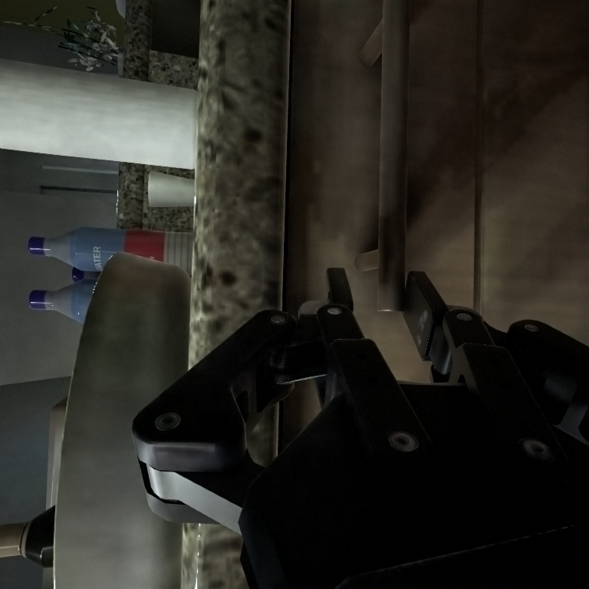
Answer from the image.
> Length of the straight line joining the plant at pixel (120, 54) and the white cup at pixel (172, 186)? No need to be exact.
21 inches
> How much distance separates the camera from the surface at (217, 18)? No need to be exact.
6 inches
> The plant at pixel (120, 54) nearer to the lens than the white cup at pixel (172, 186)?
No
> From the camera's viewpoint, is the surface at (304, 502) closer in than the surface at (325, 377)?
Yes
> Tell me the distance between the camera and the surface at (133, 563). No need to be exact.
7 inches
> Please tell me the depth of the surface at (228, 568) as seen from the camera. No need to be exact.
6 inches
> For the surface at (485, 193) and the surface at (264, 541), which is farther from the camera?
The surface at (485, 193)
